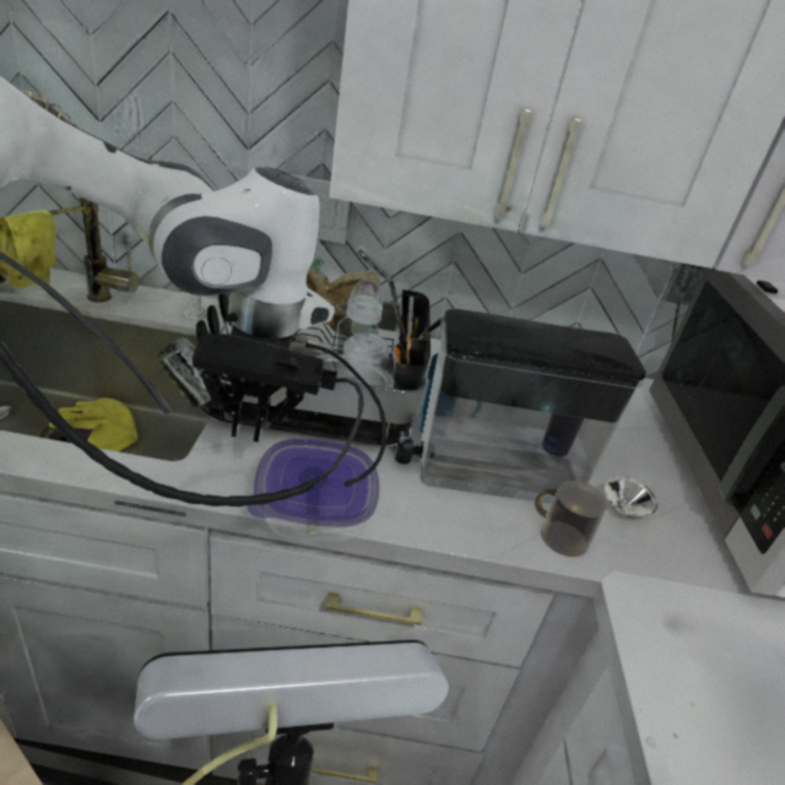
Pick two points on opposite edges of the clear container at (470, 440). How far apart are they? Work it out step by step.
True span ≈ 27.7 cm
Edges: (429, 399), (603, 453)
Span in the image = √((603 - 429)² + (453 - 399)²) = 182 px
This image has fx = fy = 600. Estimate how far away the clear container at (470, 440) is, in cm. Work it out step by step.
Depth = focal length × true span / span in the image = 600 × 27.7 / 182 = 91.3 cm
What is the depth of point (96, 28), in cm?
111.0
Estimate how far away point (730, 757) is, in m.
0.672
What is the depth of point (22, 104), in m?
0.483
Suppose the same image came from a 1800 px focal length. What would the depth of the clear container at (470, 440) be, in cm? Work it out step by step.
Depth = focal length × true span / span in the image = 1800 × 27.7 / 182 = 274.0 cm
